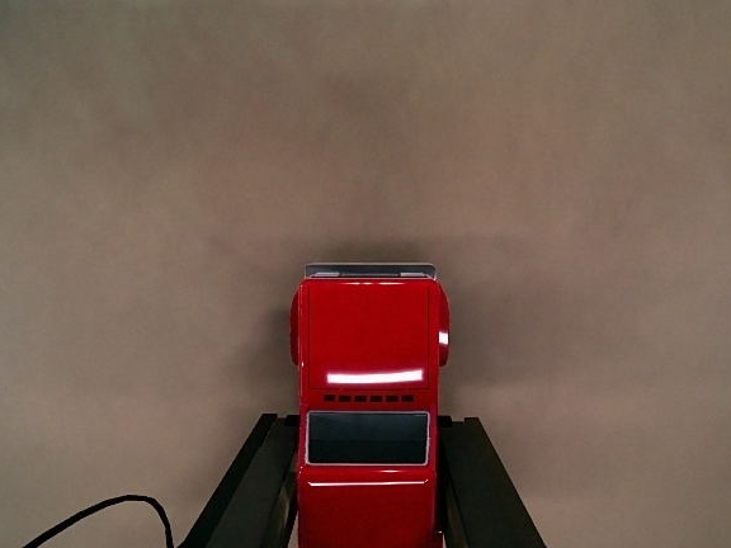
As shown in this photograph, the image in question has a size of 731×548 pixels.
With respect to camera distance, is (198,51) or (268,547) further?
(198,51)

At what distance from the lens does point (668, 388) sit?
0.11m

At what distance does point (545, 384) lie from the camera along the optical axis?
0.12 metres

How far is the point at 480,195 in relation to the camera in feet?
0.35

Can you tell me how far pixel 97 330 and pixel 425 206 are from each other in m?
0.14

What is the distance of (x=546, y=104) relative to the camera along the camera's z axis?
10.2 centimetres

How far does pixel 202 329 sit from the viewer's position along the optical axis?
0.12m

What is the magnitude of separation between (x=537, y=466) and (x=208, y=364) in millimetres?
144

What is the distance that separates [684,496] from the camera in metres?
0.12

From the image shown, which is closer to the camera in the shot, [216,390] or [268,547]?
[268,547]

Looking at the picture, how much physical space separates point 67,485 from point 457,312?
0.18 m

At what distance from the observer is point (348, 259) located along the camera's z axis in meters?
0.11

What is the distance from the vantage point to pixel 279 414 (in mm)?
124

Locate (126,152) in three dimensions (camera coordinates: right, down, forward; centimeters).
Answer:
(-8.7, -4.5, 11.3)

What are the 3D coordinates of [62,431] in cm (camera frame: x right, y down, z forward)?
(-12.5, 6.6, 13.0)

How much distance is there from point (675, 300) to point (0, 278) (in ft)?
0.87

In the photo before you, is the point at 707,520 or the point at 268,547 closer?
the point at 268,547
